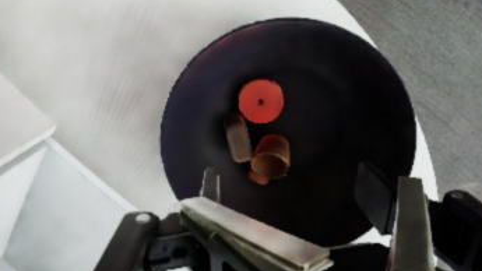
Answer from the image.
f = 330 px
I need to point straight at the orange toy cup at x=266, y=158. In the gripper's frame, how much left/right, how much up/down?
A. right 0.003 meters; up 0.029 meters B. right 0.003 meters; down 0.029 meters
B
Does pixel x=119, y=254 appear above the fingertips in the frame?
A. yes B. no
B
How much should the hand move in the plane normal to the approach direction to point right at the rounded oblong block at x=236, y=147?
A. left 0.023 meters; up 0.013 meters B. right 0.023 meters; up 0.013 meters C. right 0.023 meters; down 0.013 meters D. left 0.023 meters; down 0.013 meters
D
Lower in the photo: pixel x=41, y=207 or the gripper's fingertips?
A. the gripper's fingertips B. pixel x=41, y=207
B
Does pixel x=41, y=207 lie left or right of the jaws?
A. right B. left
B
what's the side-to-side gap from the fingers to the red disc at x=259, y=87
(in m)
left 0.006 meters
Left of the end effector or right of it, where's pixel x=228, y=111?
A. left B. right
A
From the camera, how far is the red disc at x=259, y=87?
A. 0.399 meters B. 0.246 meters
B
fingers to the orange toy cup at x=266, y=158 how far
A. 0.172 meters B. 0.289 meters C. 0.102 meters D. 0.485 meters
C
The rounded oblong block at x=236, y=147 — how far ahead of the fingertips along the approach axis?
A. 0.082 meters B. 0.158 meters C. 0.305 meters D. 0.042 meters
A
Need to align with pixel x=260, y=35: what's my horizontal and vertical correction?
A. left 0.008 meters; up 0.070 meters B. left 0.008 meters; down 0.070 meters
A
